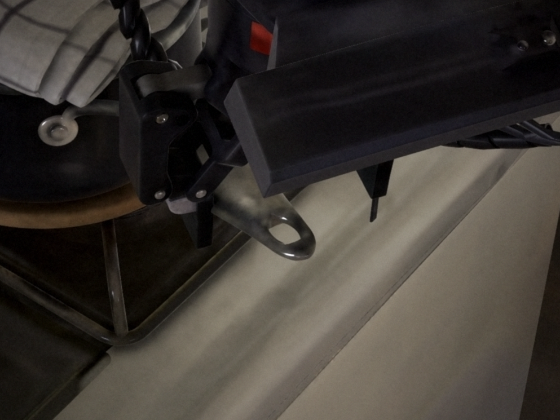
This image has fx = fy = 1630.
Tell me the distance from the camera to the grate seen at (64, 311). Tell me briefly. Somewhere near 83.7 cm.
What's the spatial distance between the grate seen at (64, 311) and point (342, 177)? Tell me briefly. Just about 18.4 cm.
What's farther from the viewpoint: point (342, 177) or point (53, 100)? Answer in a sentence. My answer is point (342, 177).
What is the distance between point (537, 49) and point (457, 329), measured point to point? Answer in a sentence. My estimate is 48.8 cm.
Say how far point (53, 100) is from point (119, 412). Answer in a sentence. I get 16.1 cm.
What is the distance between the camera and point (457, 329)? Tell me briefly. Somewhere near 101.5 cm.
